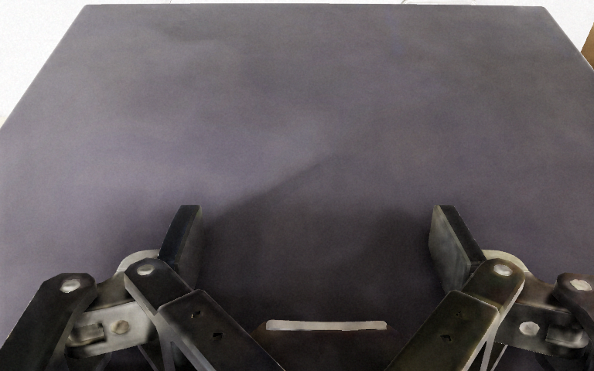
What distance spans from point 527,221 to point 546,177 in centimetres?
3.0

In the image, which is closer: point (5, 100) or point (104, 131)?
point (104, 131)

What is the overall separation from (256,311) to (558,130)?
0.171m

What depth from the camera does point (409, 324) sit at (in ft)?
0.501

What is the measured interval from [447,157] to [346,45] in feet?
0.344

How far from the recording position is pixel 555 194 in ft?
0.636

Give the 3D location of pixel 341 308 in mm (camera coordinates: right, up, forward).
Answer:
(15, -42, 157)

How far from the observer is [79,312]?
11.6 cm

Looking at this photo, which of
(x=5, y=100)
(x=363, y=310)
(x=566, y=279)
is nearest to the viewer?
(x=566, y=279)

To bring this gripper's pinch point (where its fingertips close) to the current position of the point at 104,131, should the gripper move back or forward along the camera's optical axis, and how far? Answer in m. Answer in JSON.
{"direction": "forward", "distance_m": 0.038}

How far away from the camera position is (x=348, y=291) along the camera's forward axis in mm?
161

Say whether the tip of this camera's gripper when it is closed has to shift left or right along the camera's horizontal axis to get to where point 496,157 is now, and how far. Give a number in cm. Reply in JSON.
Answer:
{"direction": "right", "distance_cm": 8.4}

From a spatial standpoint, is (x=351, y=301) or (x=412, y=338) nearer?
(x=412, y=338)

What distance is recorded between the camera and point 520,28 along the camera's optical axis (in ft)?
0.955

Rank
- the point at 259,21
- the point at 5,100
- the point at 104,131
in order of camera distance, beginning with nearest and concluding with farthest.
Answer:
the point at 104,131 < the point at 259,21 < the point at 5,100

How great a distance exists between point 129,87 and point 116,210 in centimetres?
8.8

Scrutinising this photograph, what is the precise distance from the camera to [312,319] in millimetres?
154

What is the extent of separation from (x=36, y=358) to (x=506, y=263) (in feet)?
0.393

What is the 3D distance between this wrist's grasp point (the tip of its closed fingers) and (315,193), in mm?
11

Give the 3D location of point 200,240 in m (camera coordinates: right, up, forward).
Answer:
(-0.035, -0.020, 0.167)

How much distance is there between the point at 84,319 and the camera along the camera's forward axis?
12.0 centimetres

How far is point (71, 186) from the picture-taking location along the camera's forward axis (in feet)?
0.647

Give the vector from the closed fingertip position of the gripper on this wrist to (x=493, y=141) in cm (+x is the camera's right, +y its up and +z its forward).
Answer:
(8.5, 3.1, 3.2)

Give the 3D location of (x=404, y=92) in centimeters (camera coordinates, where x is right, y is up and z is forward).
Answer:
(5.7, 4.9, 24.2)

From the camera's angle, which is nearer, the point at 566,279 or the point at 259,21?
the point at 566,279

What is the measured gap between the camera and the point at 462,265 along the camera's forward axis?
0.451 feet

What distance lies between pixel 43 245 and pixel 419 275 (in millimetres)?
142
